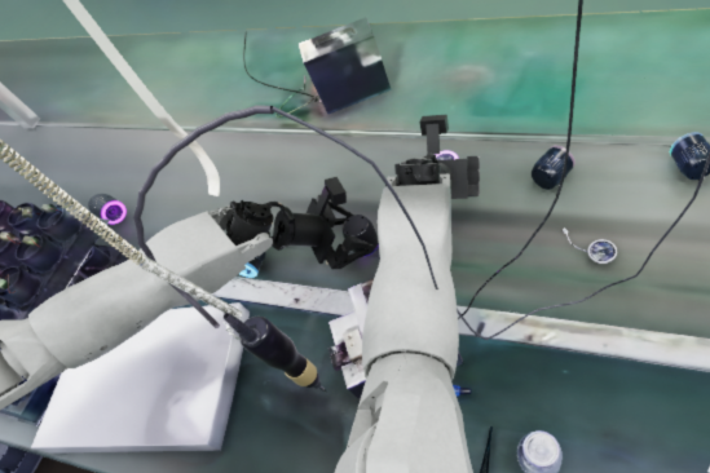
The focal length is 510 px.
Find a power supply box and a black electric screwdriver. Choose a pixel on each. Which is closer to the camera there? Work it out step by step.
Power supply box: at (329, 66), depth ≈ 110.6 cm
Black electric screwdriver: at (265, 348), depth ≈ 58.1 cm
Comparison: 58.1 < 110.6
Closer: black electric screwdriver
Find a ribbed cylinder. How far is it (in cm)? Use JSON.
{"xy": [547, 449], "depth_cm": 65.9}
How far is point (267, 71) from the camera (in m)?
1.352
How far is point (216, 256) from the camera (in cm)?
74.9
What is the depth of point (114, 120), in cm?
139.9
